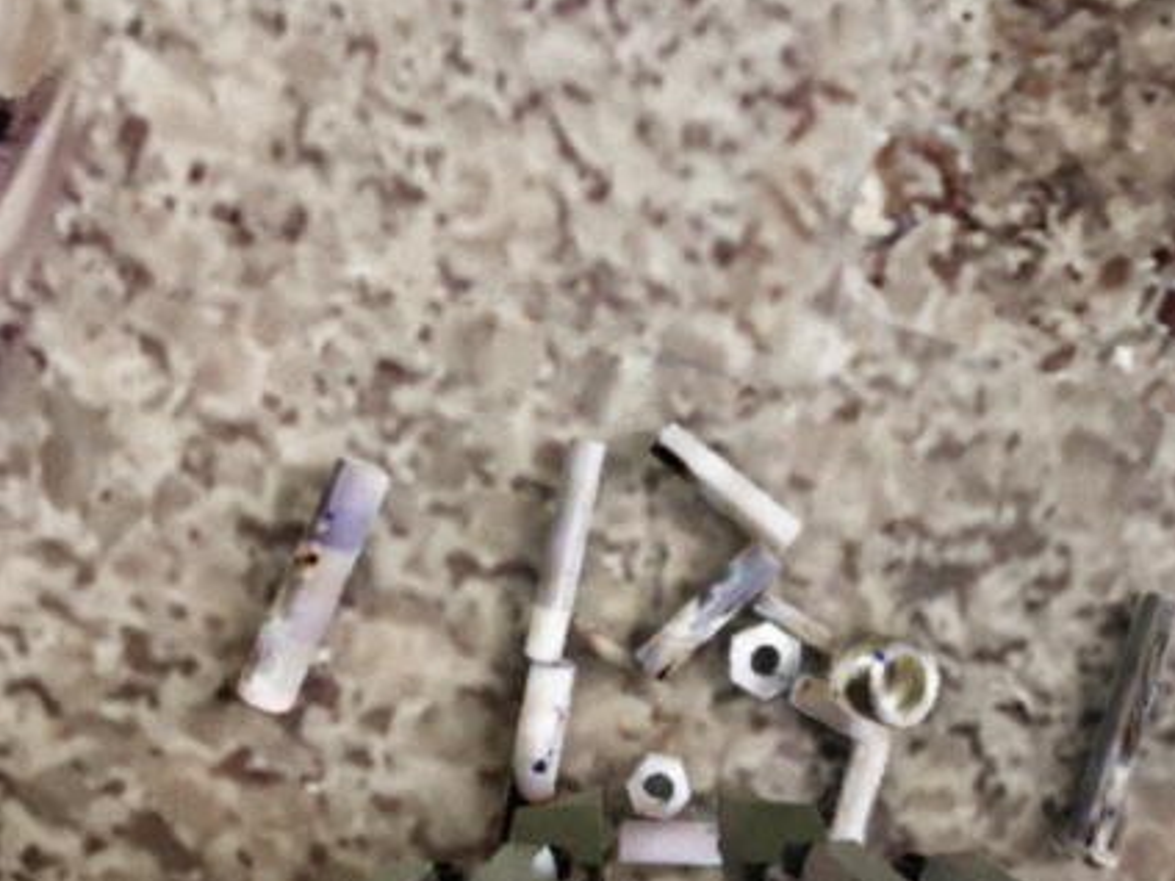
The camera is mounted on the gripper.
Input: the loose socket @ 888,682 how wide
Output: Around 1.9 centimeters.
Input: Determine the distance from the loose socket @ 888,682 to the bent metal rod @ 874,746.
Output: Around 1.1 centimeters.
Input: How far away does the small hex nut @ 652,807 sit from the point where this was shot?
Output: Around 23.0 centimeters.
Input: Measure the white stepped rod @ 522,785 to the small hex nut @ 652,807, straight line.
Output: Around 2.4 centimeters.
